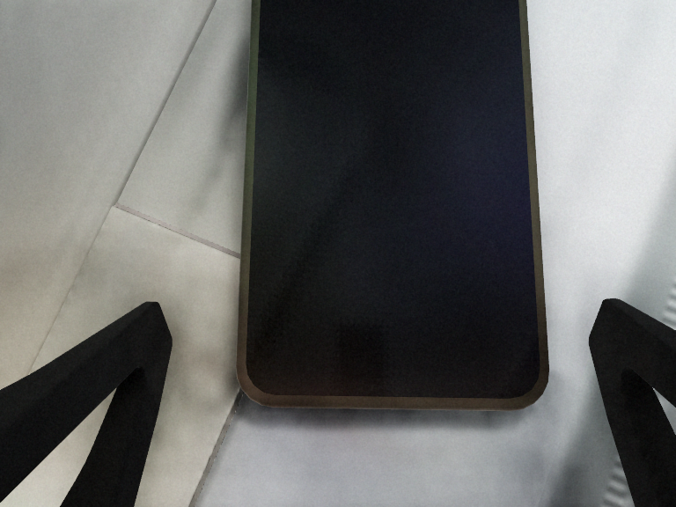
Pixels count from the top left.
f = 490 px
Q1. Can you tell how far the black phone @ (378, 193) is from the camera in centimetres?
A1. 12.5

Q2. In this picture, how far from the camera is the spot at pixel (666, 3) in centimetres?
A2. 13.9

Q3. what depth is the spot at pixel (137, 500) at
Answer in centimetres.
A3. 12.4

Q4. which one is more distant the spot at pixel (307, 390) or the spot at pixel (91, 490)
A4. spot at pixel (307, 390)

Q5. Work out how far the spot at pixel (88, 49) is from the camera's viewpoint. Answer in centimetres.
A5. 11.3

